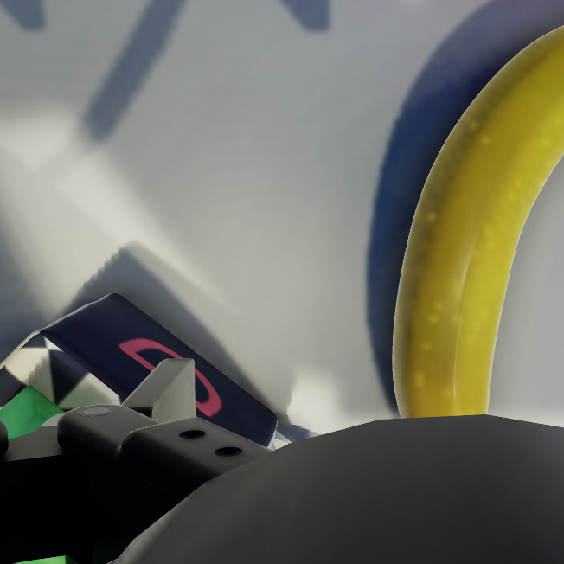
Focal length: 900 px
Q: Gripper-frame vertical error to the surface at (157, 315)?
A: For the arm to point straight at the surface at (157, 315), its up/down shift in the gripper's frame is 1.1 cm down.
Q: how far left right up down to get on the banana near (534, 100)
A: The lateral and vertical move bringing the gripper in line with the banana near (534, 100) is 4.6 cm to the right and 6.7 cm up.
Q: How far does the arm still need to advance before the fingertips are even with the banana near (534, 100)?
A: The along-axis distance from the fingertips to the banana near (534, 100) works out to 9.6 cm.
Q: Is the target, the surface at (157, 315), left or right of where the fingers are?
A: To reach the surface at (157, 315), the hand has to go left.
